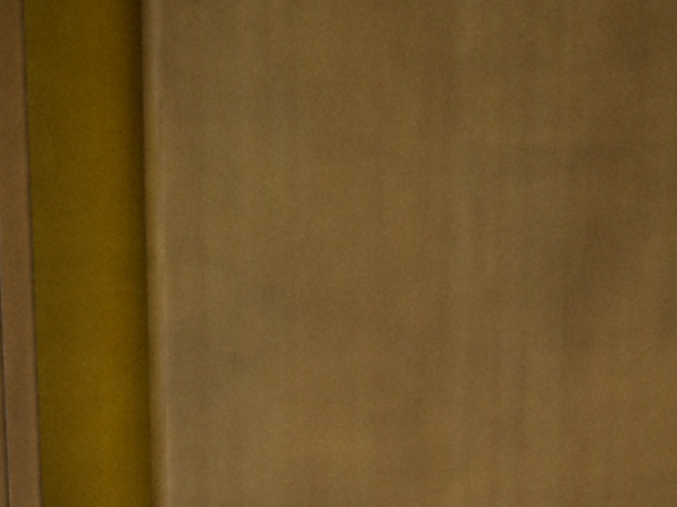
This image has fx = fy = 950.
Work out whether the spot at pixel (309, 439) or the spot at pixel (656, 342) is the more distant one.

The spot at pixel (656, 342), by depth.

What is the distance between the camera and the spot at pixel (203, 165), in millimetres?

The spot at pixel (203, 165) sits about 176 millimetres away.

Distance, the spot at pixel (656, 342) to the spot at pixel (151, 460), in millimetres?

The distance is about 117 millimetres.

